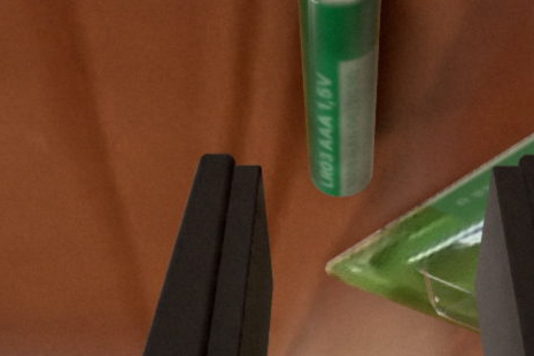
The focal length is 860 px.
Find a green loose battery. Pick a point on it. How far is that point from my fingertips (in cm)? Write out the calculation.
Where the fingertips would meet: at (375, 226), depth ≈ 10.7 cm
Green loose battery: at (345, 12), depth ≈ 10.2 cm
Forward = object depth − fingertip depth = 10.2 − 10.7 = -0.5 cm
Right of the fingertips ≈ -0.4 cm
Down from the fingertips ≈ -2.6 cm
Distance = √(forward² + right² + down²) = √((-0.5)² + (-0.4)² + (-2.6)²) = 2.7 cm
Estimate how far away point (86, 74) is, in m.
0.13
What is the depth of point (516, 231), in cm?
9.1
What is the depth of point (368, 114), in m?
0.12
